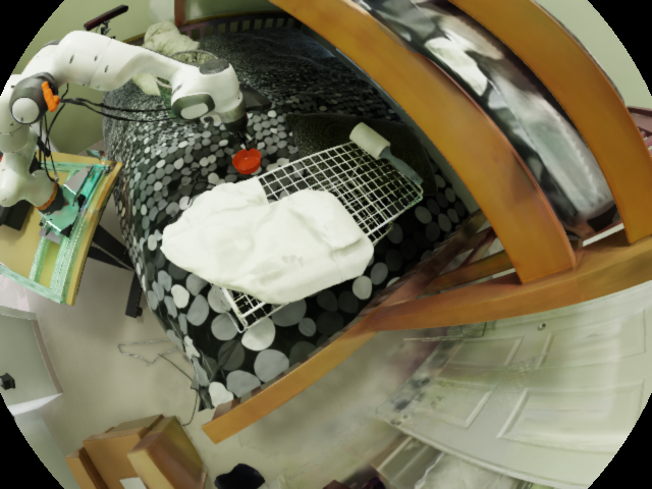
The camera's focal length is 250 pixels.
How much more distant from the viewpoint is pixel (145,223) than the white bedsheet at (277,242)?
A) 22 inches
B) 14 inches
Answer:
B
Does the red bowl at (253,156) appear closer to the camera than the lint roller at (361,131) in this picture?
A) No
B) Yes
Answer:
A
Work out whether pixel (535,68) or pixel (364,439) is the more distant one.
A) pixel (535,68)
B) pixel (364,439)
Answer:
B
depth check: pixel (595,296) vs pixel (554,94), which is farther
A) pixel (595,296)
B) pixel (554,94)
Answer:
A
Quick one: depth of pixel (123,343)?
A) 44 inches
B) 24 inches
C) 7 inches
D) 13 inches
Answer:
A
